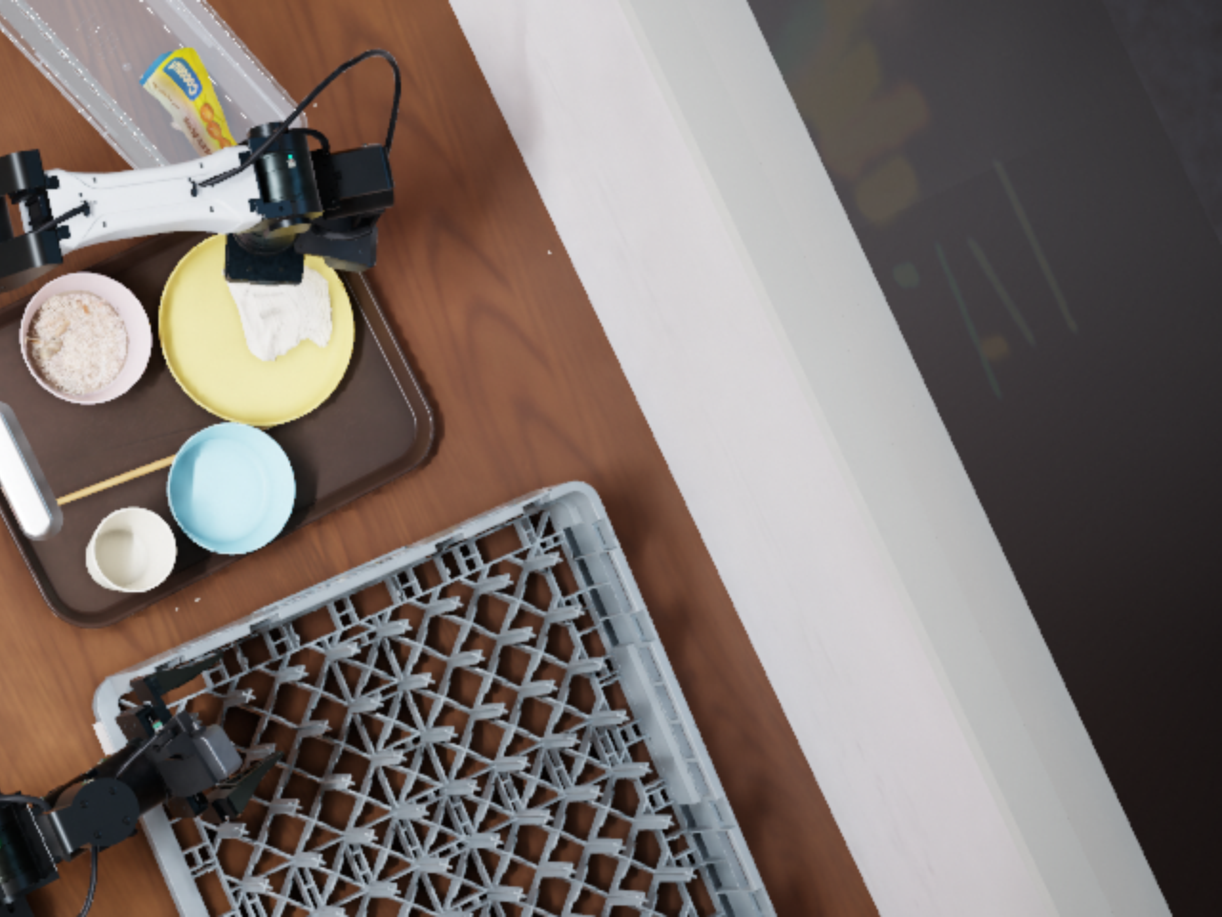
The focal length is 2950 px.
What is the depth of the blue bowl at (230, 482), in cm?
268.0
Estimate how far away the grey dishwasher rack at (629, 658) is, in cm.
274.6
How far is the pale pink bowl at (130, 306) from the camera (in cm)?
265.5
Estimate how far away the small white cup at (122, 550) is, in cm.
258.5
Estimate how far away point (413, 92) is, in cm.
283.2
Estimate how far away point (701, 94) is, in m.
2.526
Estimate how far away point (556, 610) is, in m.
2.762
